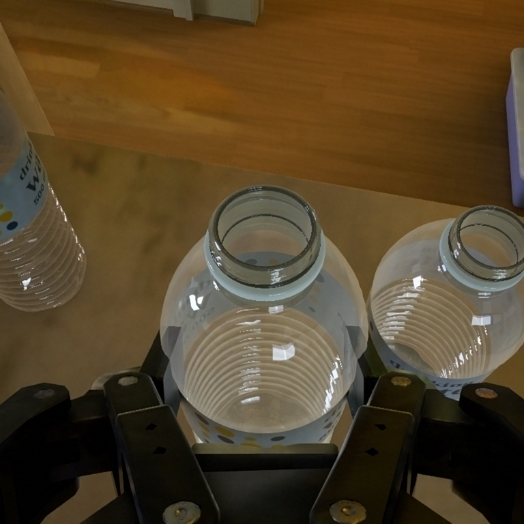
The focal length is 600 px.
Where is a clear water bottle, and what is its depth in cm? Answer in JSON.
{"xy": [275, 322], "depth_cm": 14.3}
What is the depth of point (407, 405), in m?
0.135
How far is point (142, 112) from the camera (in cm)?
161.1
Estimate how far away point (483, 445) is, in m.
0.139
